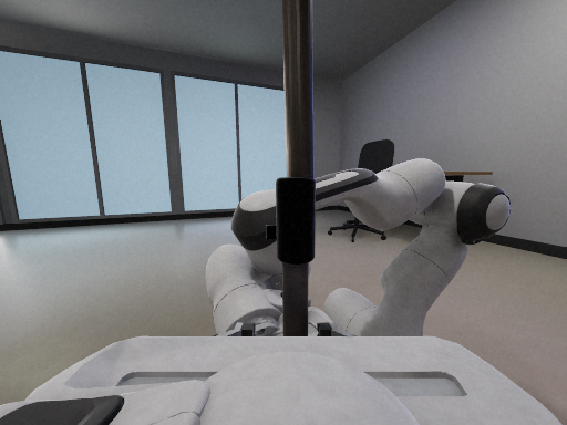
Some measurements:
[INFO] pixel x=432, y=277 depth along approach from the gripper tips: 26.7 centimetres
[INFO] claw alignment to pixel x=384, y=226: right: 18.4 centimetres, then up: 9.9 centimetres
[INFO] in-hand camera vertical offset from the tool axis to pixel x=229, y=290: up: 0.7 centimetres
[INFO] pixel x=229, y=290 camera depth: 29.9 centimetres
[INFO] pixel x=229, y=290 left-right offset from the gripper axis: left: 7.6 centimetres
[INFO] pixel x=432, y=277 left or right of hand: right
